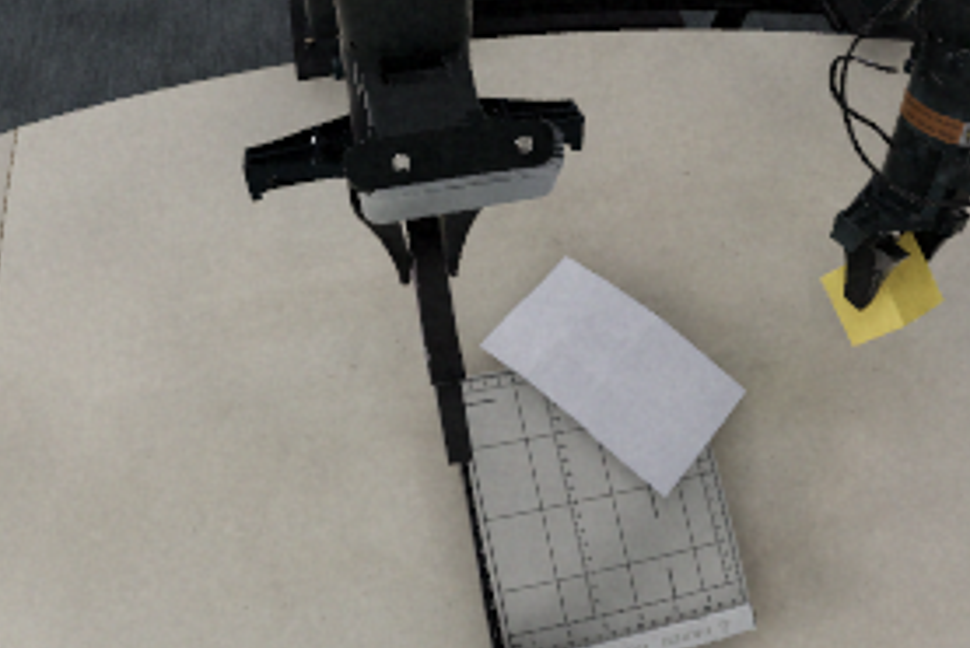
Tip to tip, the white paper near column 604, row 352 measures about 170mm.
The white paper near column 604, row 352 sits 534mm from the camera.
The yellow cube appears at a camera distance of 476mm.
